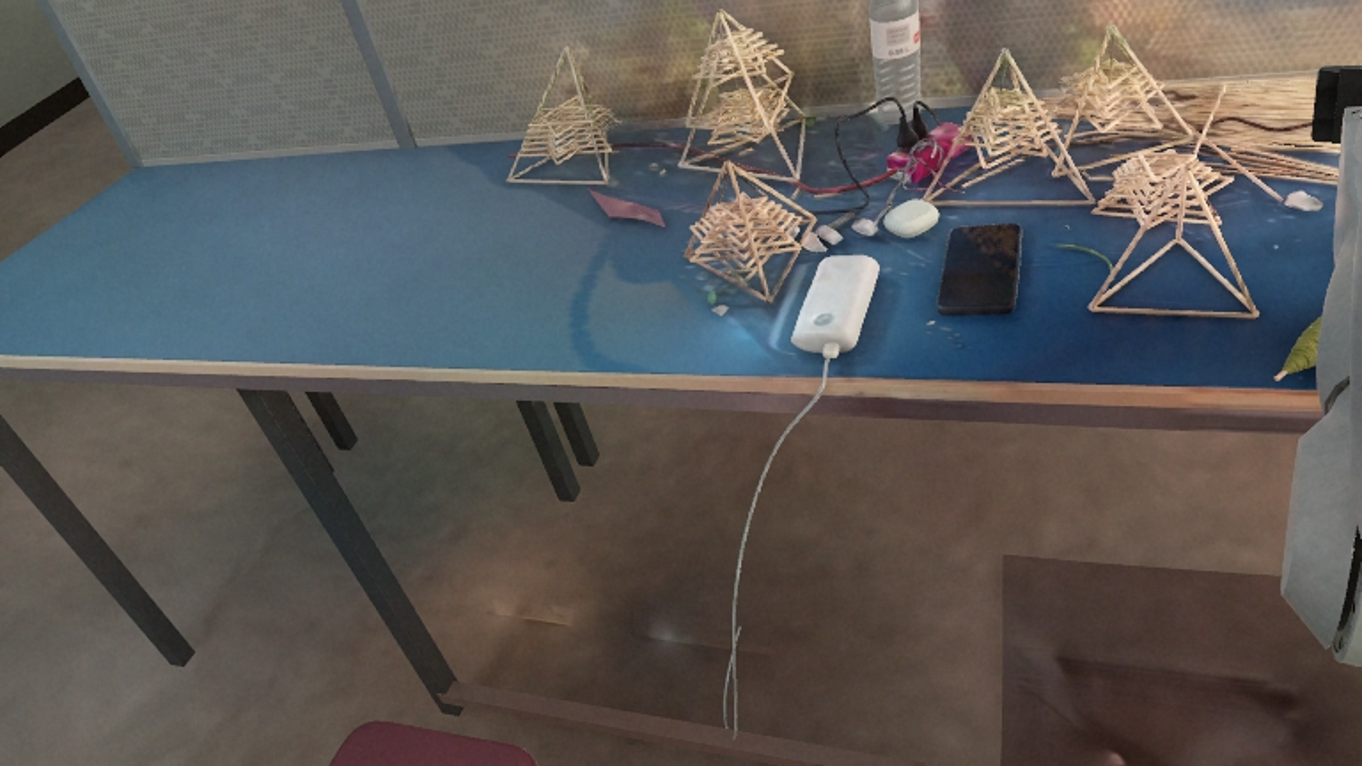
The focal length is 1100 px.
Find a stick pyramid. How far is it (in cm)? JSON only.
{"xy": [1181, 172], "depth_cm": 103.4}
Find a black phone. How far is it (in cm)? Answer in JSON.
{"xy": [981, 257], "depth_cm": 123.1}
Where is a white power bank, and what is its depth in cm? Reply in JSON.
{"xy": [827, 312], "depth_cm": 118.2}
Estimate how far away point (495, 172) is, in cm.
174.1
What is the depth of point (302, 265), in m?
1.654
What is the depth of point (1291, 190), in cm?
120.5
